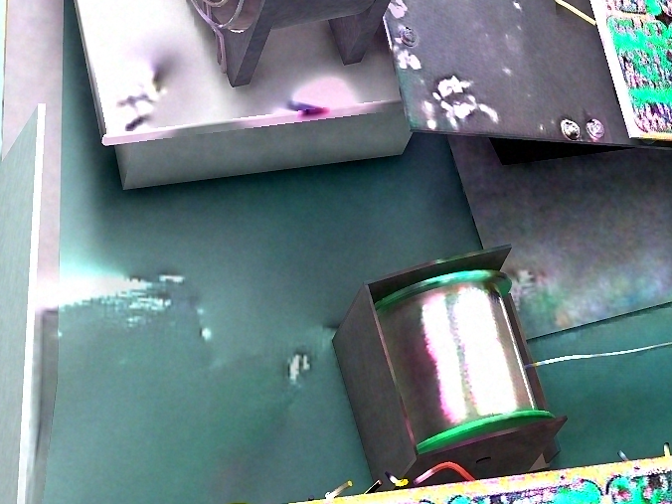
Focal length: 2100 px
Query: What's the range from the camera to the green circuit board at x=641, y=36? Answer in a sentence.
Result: From the viewpoint of this photo, the green circuit board at x=641, y=36 is 1128mm away.
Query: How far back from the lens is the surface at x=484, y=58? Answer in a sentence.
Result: As far as I can tell, the surface at x=484, y=58 is 1094mm from the camera.
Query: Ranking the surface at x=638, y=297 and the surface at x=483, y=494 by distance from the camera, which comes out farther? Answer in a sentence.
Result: Looking at the surface at x=638, y=297 and the surface at x=483, y=494, the one further back is the surface at x=638, y=297.
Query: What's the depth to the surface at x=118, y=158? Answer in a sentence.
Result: In this image, the depth of the surface at x=118, y=158 is roughly 1134mm.
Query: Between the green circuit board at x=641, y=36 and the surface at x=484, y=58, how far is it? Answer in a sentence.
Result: The straight-line distance between the surface at x=484, y=58 and the green circuit board at x=641, y=36 is 94mm.
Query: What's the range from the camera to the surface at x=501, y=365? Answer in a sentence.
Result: In camera coordinates, the surface at x=501, y=365 has a depth of 1043mm.
